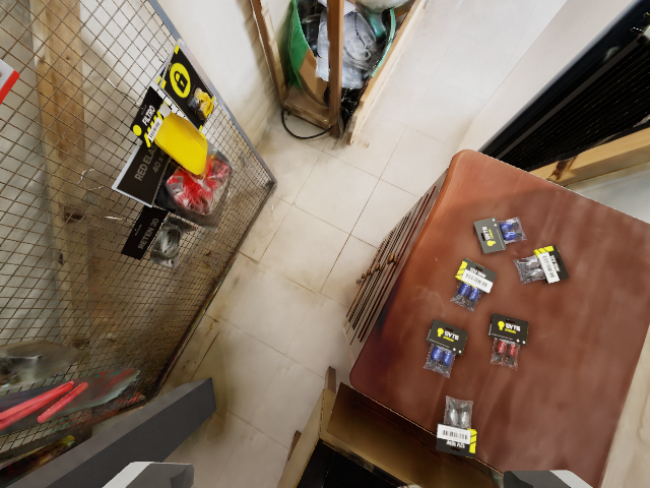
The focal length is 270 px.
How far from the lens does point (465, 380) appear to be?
44.1 cm

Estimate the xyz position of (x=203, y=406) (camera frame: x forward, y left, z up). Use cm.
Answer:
(113.6, 50.6, -67.6)

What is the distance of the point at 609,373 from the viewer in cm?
43.5

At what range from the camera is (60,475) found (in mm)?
575

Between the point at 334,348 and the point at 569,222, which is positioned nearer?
the point at 569,222

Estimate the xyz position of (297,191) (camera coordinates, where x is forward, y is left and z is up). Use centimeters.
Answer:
(141.2, 14.5, 27.1)

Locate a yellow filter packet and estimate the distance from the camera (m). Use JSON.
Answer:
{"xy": [167, 123], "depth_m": 0.695}

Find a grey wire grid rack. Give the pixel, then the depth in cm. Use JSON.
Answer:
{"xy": [151, 390], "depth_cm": 119.7}

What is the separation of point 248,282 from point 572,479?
4.427 feet

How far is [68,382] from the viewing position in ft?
2.438

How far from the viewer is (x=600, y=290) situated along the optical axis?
1.507 feet

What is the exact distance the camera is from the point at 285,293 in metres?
1.318

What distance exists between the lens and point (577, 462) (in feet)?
1.359

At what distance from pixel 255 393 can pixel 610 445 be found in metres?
1.177

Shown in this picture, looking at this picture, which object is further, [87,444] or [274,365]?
[274,365]

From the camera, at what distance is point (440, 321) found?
451 millimetres

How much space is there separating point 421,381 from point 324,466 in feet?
1.313

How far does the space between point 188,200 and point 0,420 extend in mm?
645

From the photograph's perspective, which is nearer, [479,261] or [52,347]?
[479,261]
